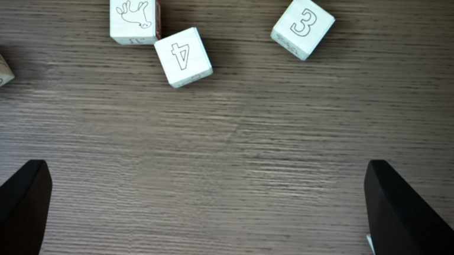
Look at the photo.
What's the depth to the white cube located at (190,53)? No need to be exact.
35 cm
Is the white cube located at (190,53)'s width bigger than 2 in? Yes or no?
no
